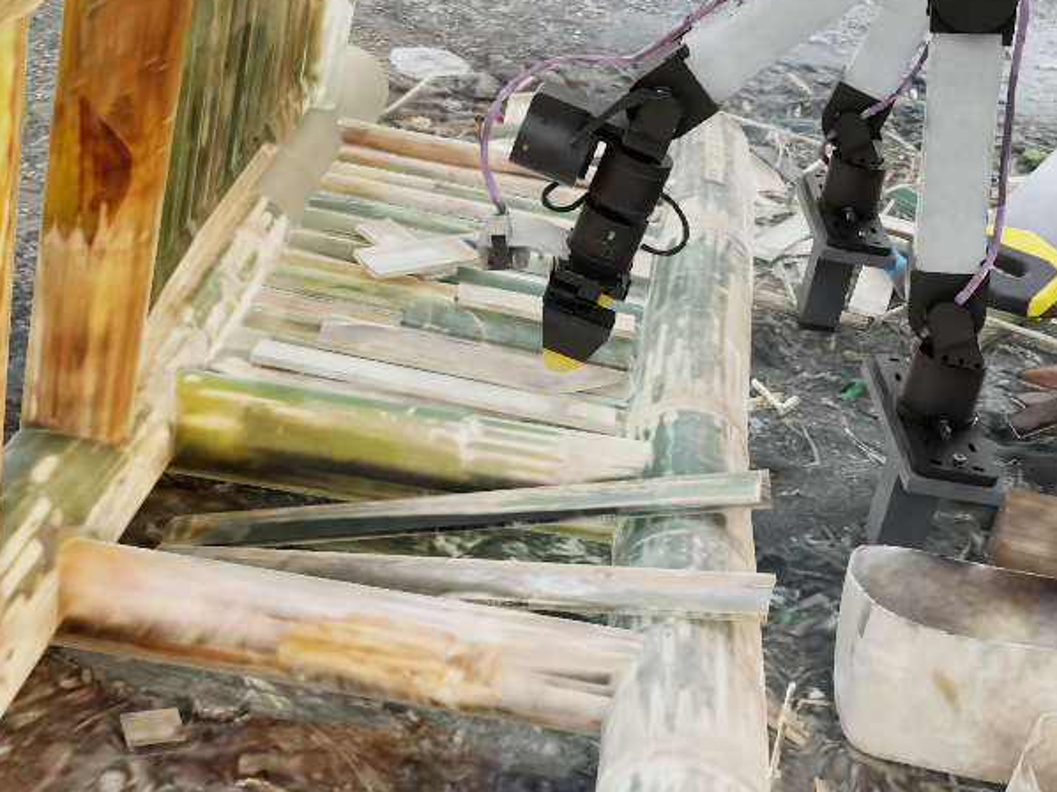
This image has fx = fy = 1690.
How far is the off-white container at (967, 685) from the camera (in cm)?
130.7
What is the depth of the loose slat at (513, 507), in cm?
134.1
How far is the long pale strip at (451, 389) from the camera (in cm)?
146.0
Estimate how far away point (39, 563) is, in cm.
114.5
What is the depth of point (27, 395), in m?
1.27
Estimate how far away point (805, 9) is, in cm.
129.0
